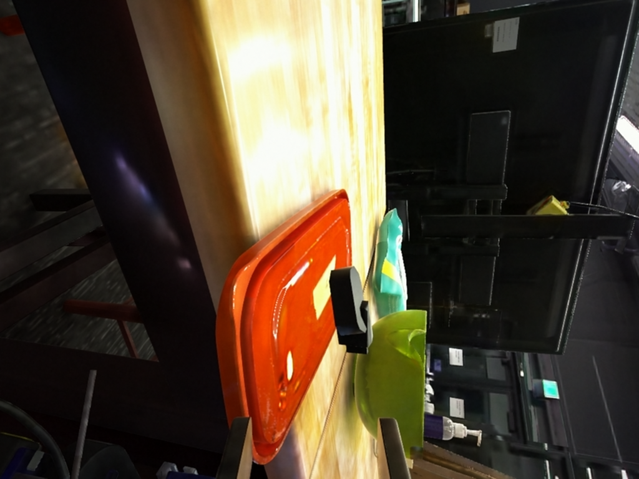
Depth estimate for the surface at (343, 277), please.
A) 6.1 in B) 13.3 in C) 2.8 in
C
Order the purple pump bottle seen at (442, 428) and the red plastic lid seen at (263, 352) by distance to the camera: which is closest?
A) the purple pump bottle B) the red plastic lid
B
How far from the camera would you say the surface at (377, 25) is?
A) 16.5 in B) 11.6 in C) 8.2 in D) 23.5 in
D
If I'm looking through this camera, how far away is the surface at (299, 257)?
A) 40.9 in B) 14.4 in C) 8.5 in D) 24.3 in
C
